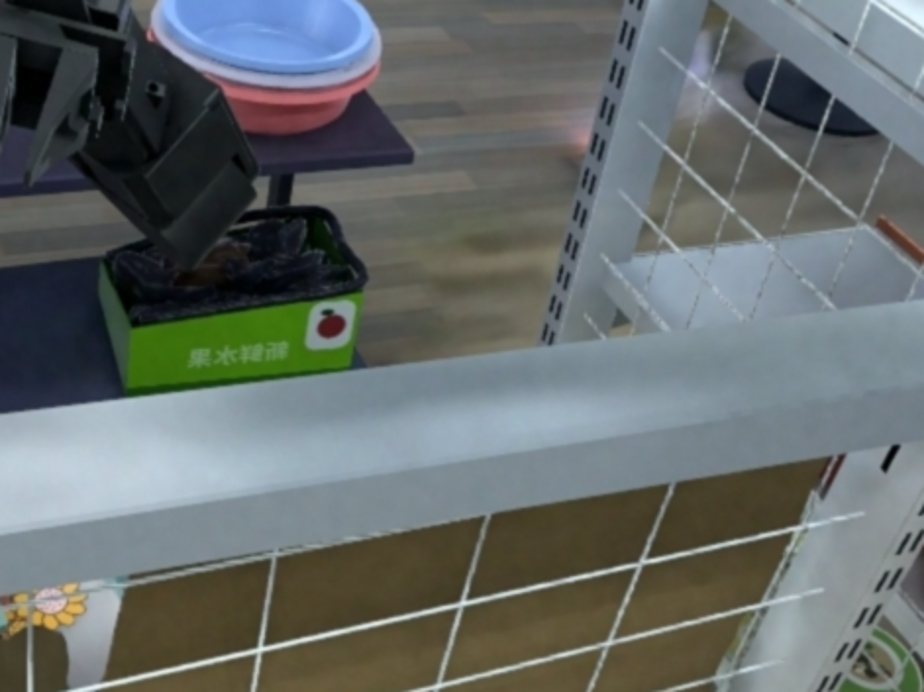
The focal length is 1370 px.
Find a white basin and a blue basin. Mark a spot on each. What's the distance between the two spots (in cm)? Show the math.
White basin: pixel (165, 36), depth: about 214.4 cm
Blue basin: pixel (210, 8), depth: about 232.2 cm
Difference across the image: about 10.4 cm
Depth difference = 232.2 - 214.4 = 17.8 cm
Total distance = sqrt(difference across the image^2 + depth difference^2) = sqrt(10.4^2 + 17.8^2) = 20.6 cm
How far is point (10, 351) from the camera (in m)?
2.427
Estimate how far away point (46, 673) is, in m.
0.658
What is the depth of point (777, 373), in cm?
67.1
